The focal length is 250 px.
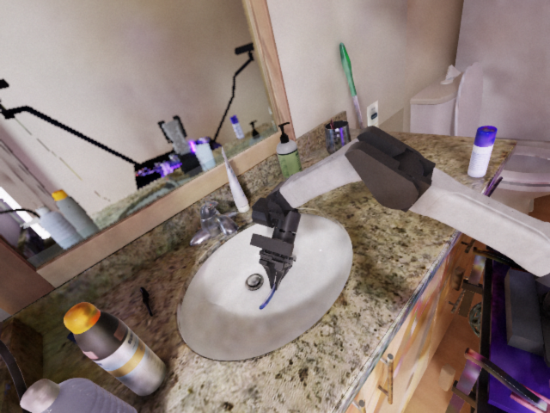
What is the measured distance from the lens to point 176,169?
65.8 centimetres

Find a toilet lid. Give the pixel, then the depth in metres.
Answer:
(467, 107), 1.382 metres

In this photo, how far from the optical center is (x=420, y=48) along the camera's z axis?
4.375ft

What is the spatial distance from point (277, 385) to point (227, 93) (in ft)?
2.214

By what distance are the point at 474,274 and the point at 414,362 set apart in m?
0.387

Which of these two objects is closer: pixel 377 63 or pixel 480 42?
pixel 377 63

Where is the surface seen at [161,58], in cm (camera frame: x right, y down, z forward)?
(-25.8, -33.6, 56.4)

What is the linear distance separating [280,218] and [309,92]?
563 mm

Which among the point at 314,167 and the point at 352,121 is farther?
the point at 352,121

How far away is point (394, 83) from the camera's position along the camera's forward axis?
1.258m

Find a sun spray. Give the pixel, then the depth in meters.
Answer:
(133, 360), 0.356 meters

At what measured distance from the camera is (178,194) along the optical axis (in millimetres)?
664

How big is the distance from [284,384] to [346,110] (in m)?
1.018

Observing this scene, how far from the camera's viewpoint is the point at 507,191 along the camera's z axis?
1.346 meters

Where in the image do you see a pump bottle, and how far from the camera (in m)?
[289,162], 0.783 m

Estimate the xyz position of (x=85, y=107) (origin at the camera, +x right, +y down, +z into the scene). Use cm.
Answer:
(-38.3, -19.9, 50.3)

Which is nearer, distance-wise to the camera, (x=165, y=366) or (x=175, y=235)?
(x=165, y=366)

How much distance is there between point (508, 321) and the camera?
42.6cm

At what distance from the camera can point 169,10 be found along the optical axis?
21.63 inches

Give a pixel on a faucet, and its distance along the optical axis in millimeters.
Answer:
(220, 224), 594 millimeters

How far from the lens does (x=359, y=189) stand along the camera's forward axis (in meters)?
0.695
